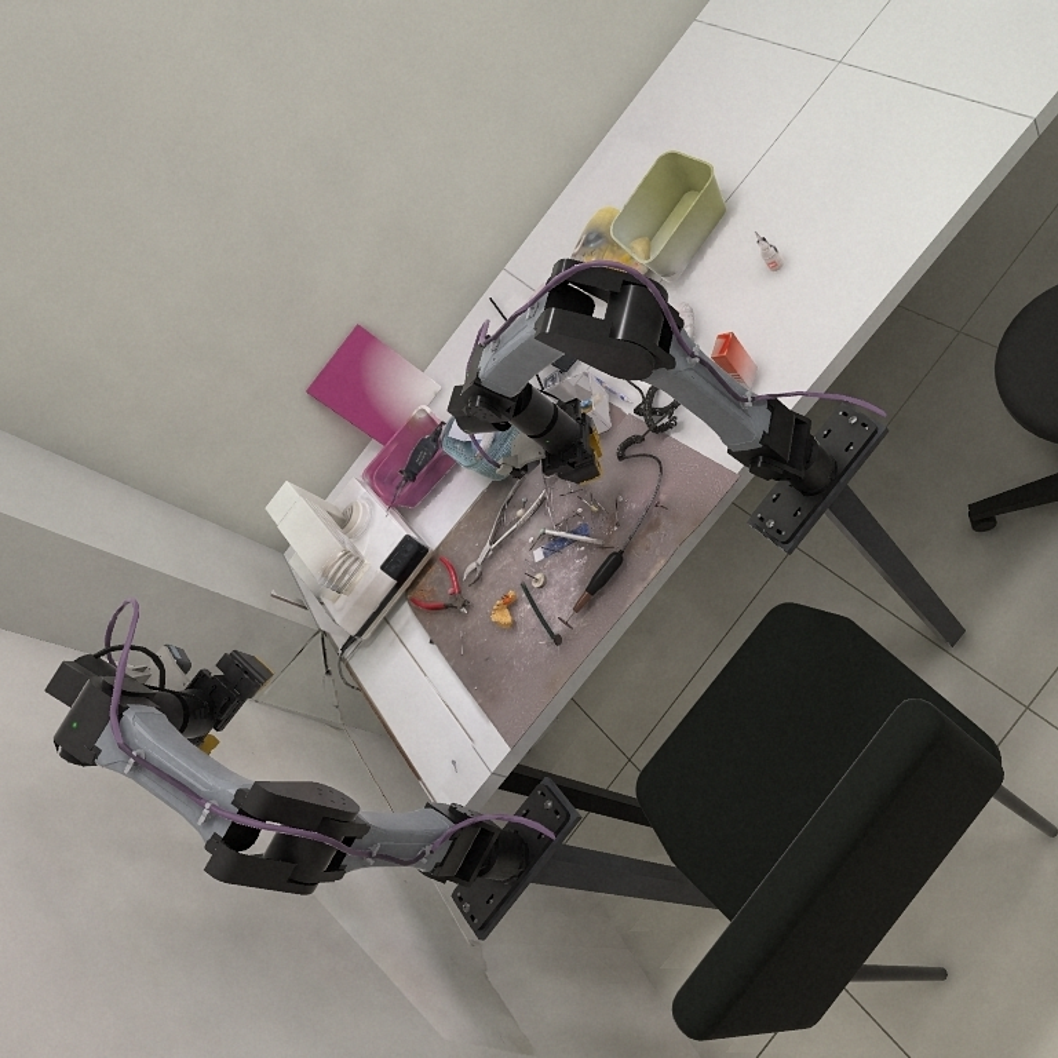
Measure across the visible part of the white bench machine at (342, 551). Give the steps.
Real span ≈ 27.0 cm
Edges: (281, 486), (392, 605)
Span in the image = √((392 - 281)² + (605 - 486)²) = 163 px
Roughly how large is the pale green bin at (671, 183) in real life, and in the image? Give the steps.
Real span ≈ 18.8 cm
Edges: (637, 260), (707, 162)
Span in the image = √((707 - 637)² + (260 - 162)²) = 120 px
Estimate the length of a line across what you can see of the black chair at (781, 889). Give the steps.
Real span ≈ 38.4 cm
Edges: (675, 1022), (938, 693)
Span in the image = √((938 - 675)² + (1022 - 693)²) = 421 px
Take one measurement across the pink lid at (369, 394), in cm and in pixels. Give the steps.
Real span ≈ 14.9 cm
Edges: (350, 421), (399, 355)
Span in the image = √((399 - 350)² + (421 - 355)²) = 82 px
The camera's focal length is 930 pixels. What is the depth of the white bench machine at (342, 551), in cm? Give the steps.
Distance from the camera = focal length · real span / span in the image = 930 · 27.0 / 163 = 154.0 cm
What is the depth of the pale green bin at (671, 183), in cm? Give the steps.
Distance from the camera = focal length · real span / span in the image = 930 · 18.8 / 120 = 145.7 cm
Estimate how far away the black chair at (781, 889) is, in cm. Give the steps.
Distance from the camera = focal length · real span / span in the image = 930 · 38.4 / 421 = 84.8 cm
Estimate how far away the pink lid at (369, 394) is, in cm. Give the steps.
Distance from the camera = focal length · real span / span in the image = 930 · 14.9 / 82 = 169.0 cm
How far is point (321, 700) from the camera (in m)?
1.741
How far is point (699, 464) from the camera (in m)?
1.362
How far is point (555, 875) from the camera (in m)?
1.309
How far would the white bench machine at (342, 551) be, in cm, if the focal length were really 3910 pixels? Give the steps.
Distance from the camera = focal length · real span / span in the image = 3910 · 27.0 / 163 = 647.7 cm
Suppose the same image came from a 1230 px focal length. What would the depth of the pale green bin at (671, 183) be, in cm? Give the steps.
Distance from the camera = focal length · real span / span in the image = 1230 · 18.8 / 120 = 192.7 cm
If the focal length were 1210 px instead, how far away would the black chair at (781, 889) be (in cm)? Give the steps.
Distance from the camera = focal length · real span / span in the image = 1210 · 38.4 / 421 = 110.4 cm
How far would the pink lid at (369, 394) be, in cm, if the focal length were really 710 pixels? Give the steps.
Distance from the camera = focal length · real span / span in the image = 710 · 14.9 / 82 = 129.0 cm
